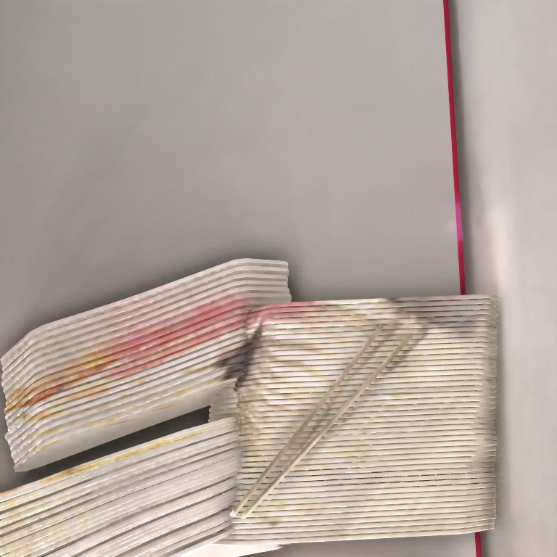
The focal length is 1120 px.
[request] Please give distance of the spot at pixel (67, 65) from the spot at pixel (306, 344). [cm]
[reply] About 12.6 centimeters
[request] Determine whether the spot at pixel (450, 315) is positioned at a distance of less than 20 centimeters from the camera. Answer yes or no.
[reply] No
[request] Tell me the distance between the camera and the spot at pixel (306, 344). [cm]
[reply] About 33.8 centimeters
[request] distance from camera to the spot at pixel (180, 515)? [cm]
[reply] About 33.1 centimeters
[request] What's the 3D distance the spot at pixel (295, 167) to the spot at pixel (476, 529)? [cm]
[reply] About 13.1 centimeters
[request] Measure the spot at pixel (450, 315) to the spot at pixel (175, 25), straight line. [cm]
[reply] About 13.6 centimeters
